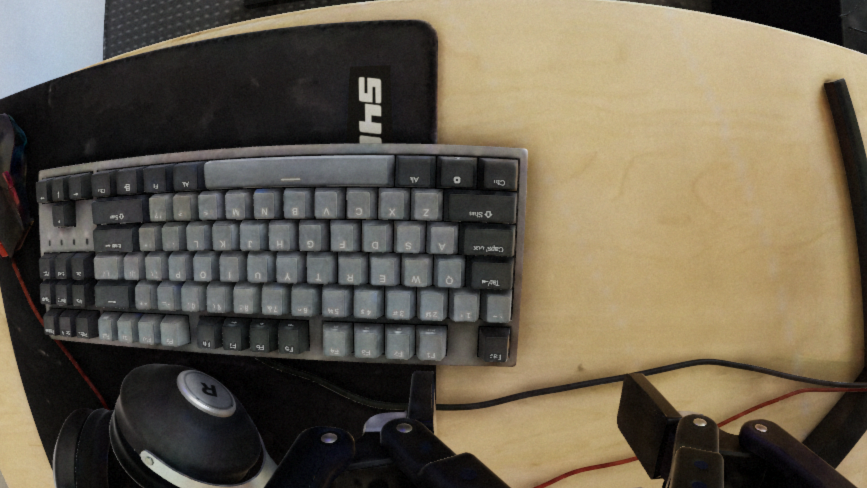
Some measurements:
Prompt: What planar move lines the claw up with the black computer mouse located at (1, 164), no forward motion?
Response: Left 15 inches; up 5 inches

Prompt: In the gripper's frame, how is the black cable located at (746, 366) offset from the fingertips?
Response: Right 8 inches; down 2 inches; forward 6 inches

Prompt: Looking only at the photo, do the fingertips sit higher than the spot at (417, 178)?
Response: No

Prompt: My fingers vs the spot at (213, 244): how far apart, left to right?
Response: Left 7 inches

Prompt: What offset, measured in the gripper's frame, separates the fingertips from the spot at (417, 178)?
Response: Left 2 inches; up 3 inches; forward 4 inches

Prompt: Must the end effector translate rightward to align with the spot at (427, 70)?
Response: No

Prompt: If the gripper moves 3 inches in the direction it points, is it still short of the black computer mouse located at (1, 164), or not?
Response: Yes

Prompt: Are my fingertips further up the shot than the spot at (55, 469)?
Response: Yes

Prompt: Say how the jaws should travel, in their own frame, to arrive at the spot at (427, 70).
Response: Left 2 inches; up 6 inches; forward 6 inches

